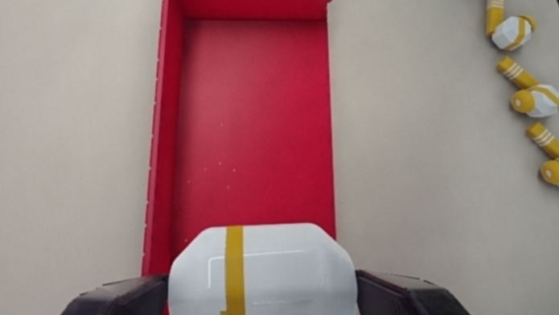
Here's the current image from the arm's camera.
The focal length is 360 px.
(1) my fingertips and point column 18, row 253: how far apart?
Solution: Roughly 128 millimetres.
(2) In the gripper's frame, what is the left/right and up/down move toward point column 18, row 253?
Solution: 106 millimetres left; 29 millimetres down.
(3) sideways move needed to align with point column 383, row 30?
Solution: 63 millimetres right.
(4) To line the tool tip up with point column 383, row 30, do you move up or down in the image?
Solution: Up.
